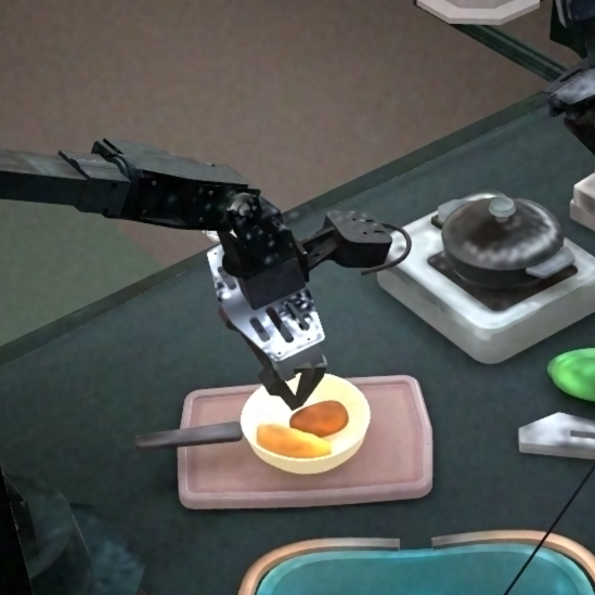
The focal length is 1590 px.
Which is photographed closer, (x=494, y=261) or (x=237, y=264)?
(x=237, y=264)

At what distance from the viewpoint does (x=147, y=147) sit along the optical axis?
1.175m

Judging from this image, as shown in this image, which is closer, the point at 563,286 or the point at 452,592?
the point at 452,592

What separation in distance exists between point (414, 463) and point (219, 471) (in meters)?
0.171

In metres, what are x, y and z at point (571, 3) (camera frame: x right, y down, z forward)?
(0.247, -0.264, 1.431)

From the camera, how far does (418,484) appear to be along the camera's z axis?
1364mm

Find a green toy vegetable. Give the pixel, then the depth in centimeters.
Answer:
(594, 383), 143.0 centimeters

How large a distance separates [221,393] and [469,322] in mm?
240

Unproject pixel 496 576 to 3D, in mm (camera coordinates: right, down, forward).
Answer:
(149, 209, 1190)

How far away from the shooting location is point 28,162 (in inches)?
42.49

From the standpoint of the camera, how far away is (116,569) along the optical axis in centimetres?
128.5

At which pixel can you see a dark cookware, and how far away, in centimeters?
[481, 237], 150.0 centimeters

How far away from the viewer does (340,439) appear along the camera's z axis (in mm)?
1416

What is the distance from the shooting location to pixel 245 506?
137.2 centimetres

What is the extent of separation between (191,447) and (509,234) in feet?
1.181

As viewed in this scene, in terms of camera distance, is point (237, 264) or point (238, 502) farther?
point (238, 502)

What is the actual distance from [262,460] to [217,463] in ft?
0.132

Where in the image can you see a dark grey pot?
[520,276]

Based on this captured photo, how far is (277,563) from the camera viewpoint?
1.186 metres

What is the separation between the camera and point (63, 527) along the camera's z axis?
122.5 cm
